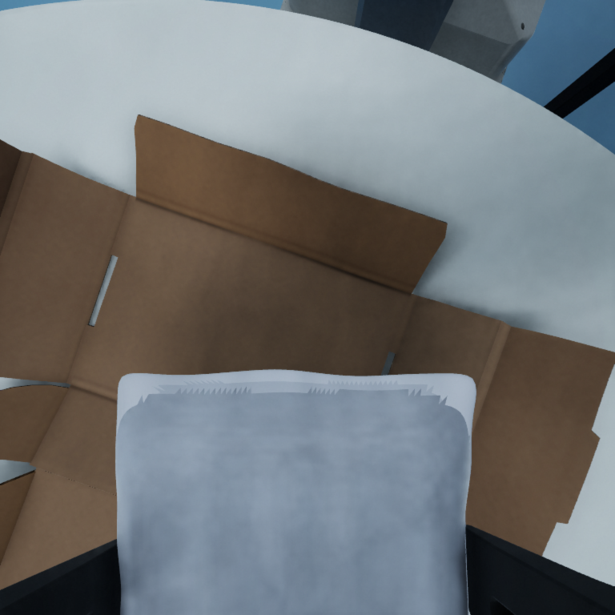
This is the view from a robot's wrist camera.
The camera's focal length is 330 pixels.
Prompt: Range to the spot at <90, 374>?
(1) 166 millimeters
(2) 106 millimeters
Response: 1

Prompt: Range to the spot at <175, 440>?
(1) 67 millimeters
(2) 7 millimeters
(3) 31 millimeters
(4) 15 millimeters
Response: 1

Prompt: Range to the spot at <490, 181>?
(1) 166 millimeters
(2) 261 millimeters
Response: 1

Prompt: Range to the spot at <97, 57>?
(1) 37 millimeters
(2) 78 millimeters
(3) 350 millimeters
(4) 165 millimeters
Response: 4

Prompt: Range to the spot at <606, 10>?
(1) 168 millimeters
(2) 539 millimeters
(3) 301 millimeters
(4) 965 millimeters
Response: 4

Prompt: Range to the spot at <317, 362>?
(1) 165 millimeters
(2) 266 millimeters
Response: 1

